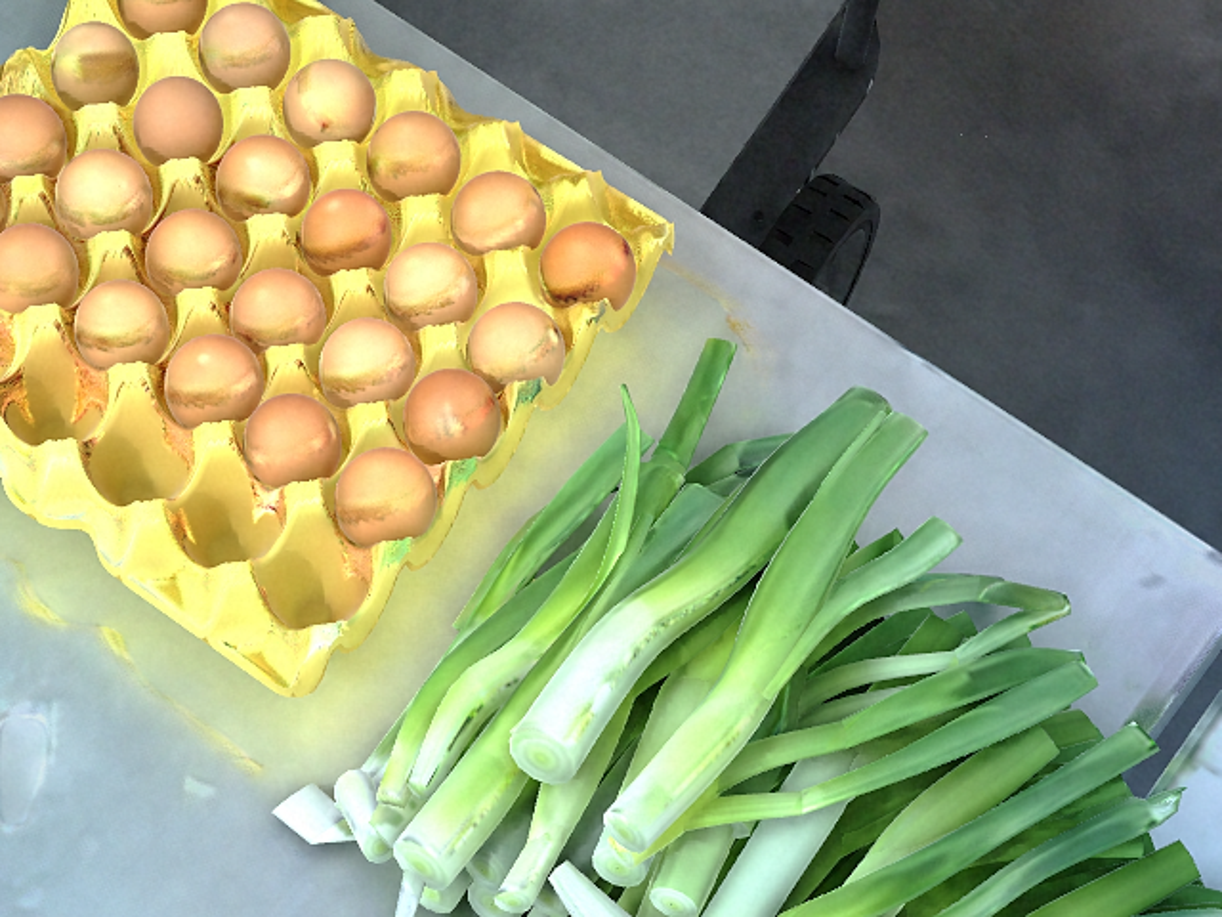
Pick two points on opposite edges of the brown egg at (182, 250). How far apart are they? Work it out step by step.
Physical size ≈ 4.3 cm
Edges: (145, 254), (240, 246)
Size in the image = sqrt((240 - 145)^2 + (254 - 246)^2) = 95 px
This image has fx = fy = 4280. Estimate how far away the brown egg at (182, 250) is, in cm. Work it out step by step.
Depth = focal length * physical size / size in the image = 4280 * 4.3 / 95 = 193.7 cm
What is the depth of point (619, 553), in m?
1.861
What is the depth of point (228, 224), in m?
1.934
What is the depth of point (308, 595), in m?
1.897
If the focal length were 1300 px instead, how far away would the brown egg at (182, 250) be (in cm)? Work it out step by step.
Depth = focal length * physical size / size in the image = 1300 * 4.3 / 95 = 58.8 cm
